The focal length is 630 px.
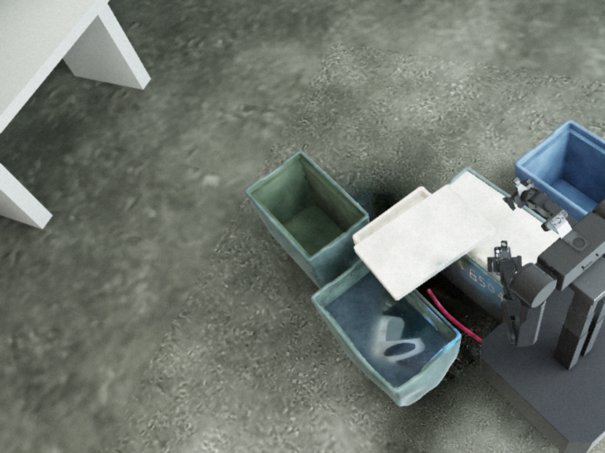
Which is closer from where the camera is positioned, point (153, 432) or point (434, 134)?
point (153, 432)

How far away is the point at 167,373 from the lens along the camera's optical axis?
342.7 cm

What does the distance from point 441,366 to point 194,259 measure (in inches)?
66.61

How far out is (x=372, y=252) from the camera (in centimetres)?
292.3

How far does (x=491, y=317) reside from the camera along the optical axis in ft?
10.474

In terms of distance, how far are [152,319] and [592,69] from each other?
10.098ft

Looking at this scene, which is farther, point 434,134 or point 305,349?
point 434,134

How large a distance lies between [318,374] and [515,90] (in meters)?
2.168

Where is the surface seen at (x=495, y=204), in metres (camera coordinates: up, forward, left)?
(0.108, 3.037, -0.934)

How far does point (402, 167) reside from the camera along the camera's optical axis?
3.822 meters

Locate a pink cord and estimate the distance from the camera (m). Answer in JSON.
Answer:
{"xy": [480, 340], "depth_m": 3.113}

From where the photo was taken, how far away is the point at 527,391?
2720 millimetres

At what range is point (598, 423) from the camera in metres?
2.590

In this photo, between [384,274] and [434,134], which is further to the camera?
[434,134]

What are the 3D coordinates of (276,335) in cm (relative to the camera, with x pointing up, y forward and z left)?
(-59.1, 340.6, 14.3)

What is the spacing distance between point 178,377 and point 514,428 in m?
1.729

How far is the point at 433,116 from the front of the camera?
398.5 cm

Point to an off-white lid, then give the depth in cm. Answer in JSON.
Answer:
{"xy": [395, 248], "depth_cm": 290.6}

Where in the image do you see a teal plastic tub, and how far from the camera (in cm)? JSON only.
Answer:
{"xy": [410, 390], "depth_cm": 268.6}

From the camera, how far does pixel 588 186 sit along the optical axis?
3351mm
